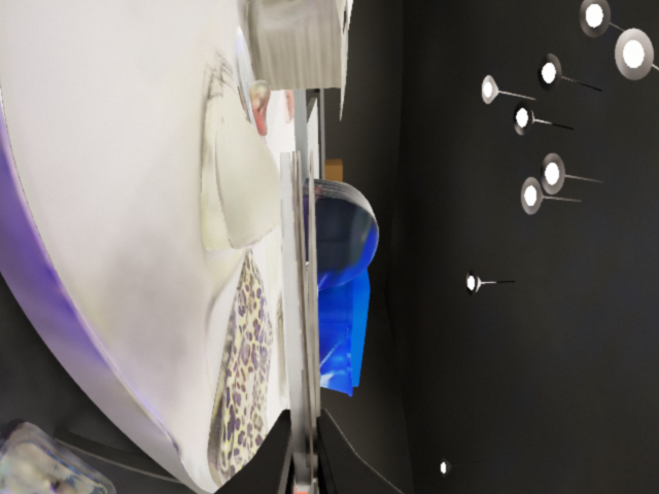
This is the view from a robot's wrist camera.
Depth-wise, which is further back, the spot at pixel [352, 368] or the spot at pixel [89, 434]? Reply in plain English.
For the spot at pixel [352, 368] versus the spot at pixel [89, 434], the deeper object is the spot at pixel [352, 368].
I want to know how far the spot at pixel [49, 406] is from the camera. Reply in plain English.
The estimated depth of the spot at pixel [49, 406] from the camera is 58.4 cm.
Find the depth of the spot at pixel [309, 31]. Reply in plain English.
From the viewpoint of this photo, the spot at pixel [309, 31] is 28.6 cm away.
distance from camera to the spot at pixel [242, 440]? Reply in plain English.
As far as I can tell, the spot at pixel [242, 440] is 23.6 cm from the camera.
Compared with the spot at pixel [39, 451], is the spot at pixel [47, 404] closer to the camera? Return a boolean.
False
